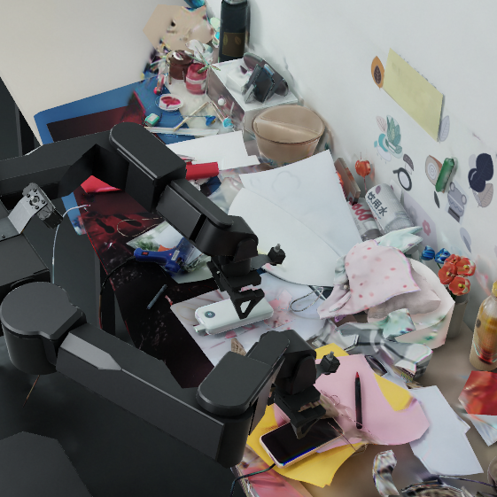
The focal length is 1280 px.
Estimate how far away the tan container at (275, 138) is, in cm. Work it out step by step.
True size ≈ 17.1 cm
Edge pixels: (256, 142), (324, 121)
Size in pixels = √((324 - 256)² + (142 - 121)²) = 71 px
Depth = focal length × true size / size in pixels = 1280 × 17.1 / 71 = 308.3 cm
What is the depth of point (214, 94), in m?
3.231
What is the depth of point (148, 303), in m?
2.660
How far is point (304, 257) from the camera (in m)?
2.750
